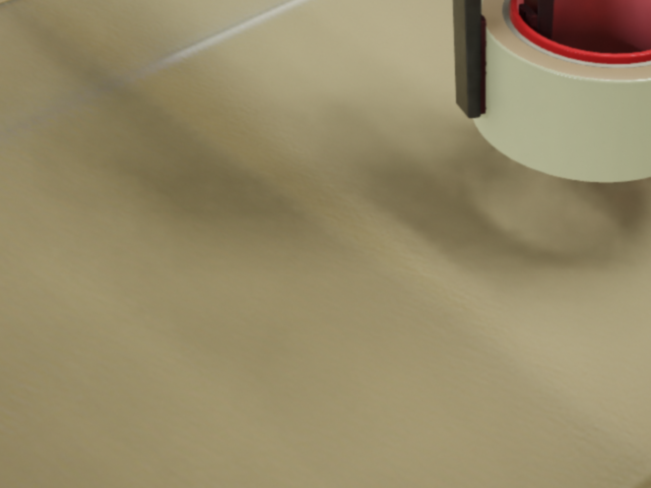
The spot at pixel 191,216 has a depth from the camera of 26.1 inches.
The photo places the spot at pixel 39,348 at a depth of 23.6 inches.
From the viewpoint of this photo, the spot at pixel 619,145 is 24.1 inches away.
From the viewpoint of this photo, the spot at pixel 266,122 is 28.1 inches away.
